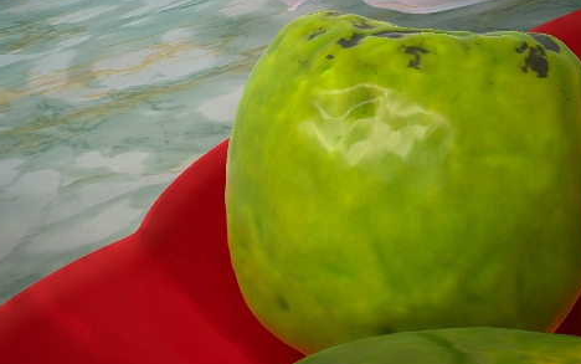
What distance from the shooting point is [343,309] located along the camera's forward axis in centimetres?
17.8

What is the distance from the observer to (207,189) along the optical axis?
0.235 meters

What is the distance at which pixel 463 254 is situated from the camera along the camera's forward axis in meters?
0.172

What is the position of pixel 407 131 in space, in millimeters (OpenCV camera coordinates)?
(19, -8, 173)

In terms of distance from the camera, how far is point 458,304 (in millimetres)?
175

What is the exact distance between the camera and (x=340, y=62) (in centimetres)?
17.9

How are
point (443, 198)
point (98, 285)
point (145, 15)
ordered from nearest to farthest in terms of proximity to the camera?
point (443, 198)
point (98, 285)
point (145, 15)

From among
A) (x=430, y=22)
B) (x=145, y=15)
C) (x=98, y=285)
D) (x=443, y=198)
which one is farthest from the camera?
(x=145, y=15)

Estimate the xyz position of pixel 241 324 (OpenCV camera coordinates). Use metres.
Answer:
(-0.010, 0.029, 0.217)

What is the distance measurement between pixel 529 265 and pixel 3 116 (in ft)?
1.224

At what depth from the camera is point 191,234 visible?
225mm

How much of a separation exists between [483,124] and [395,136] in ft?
0.046

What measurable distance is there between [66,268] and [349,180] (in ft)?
0.214

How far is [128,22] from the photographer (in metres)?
0.593

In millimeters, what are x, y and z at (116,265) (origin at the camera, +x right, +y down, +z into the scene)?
(-34, 16, 212)

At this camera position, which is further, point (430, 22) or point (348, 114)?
point (430, 22)

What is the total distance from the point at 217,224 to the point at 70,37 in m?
0.396

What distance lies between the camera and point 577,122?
0.178 metres

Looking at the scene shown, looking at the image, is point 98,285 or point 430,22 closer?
point 98,285

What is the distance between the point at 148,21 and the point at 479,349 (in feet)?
1.511

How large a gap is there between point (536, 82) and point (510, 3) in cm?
26.6

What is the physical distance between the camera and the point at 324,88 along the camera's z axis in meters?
0.179

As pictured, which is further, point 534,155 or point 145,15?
point 145,15
